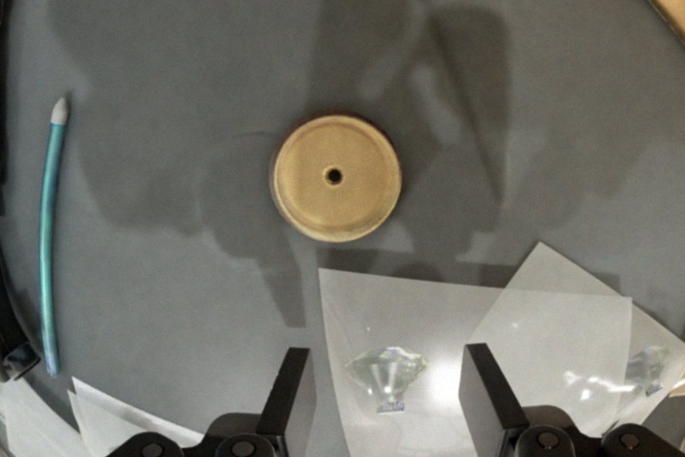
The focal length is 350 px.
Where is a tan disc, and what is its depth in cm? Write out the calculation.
Location: (335, 204)
Opposite edges: (288, 128), (382, 222)
Span in the image = sqrt((382 - 288)**2 + (222 - 128)**2) = 133 px
Physical span ~ 4.1 cm
Distance from the camera = focal length * physical span / span in the image = 350 * 4.1 / 133 = 10.8 cm
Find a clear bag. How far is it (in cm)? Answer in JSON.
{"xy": [647, 354], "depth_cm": 10.8}
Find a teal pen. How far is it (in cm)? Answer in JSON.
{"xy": [46, 211], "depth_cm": 10.4}
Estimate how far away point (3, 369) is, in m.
0.094
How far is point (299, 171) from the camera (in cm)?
10.4
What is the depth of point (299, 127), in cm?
10.2
